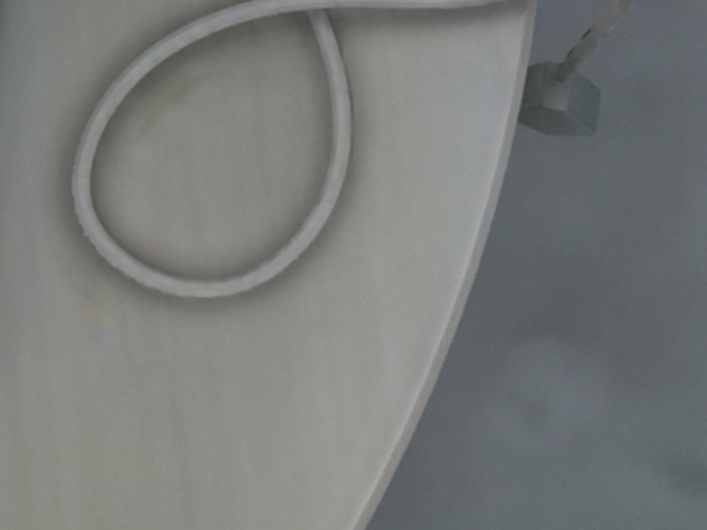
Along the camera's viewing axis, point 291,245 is 114.5 centimeters out.
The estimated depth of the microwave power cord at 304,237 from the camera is 114.5 centimeters.
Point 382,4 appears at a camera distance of 115.8 centimeters.
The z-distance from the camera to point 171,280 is 114.2 centimeters.
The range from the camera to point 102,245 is 114.4 centimeters.
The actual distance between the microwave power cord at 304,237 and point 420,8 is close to 8.4 centimeters.
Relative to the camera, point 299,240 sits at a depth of 114.5 centimeters.
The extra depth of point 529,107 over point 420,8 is 21.6 centimeters.
